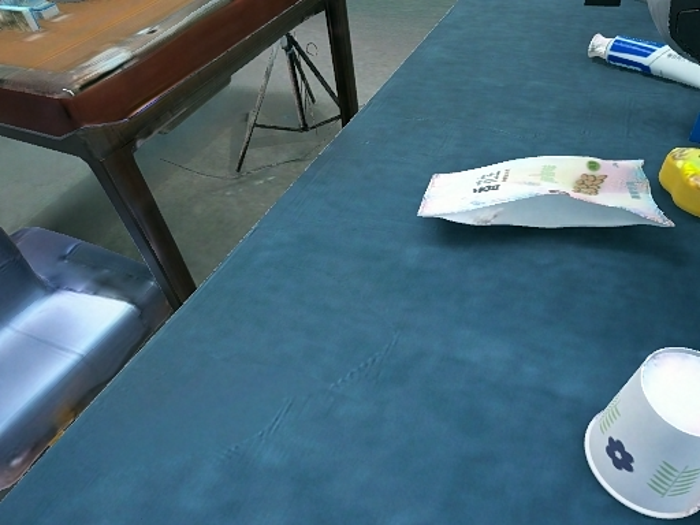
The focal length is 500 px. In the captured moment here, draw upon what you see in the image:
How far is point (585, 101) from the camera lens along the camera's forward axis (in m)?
0.639

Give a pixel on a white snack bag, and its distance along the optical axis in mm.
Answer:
(483, 200), 457 mm

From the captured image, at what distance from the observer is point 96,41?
1.002 m

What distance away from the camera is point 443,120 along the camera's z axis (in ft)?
2.110

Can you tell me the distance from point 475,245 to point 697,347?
193 mm

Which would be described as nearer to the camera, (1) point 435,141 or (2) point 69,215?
(1) point 435,141

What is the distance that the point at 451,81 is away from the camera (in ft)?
2.350

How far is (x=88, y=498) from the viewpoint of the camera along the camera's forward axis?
34.5 centimetres

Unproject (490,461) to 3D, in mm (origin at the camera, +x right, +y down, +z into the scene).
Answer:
(94, 133, 334)

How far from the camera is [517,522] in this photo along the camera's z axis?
306 millimetres

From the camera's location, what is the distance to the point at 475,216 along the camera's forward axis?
45.7cm

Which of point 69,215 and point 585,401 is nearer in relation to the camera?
point 585,401

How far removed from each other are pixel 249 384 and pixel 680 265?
38.1 centimetres

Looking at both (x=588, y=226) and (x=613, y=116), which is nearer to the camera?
(x=588, y=226)

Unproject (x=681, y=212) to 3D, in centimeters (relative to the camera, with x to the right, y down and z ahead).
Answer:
(31.9, -4.8, 48.0)

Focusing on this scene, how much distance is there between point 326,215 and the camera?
0.534 m

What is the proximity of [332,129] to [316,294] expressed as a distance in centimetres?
175.2

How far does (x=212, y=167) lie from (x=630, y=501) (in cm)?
191.2
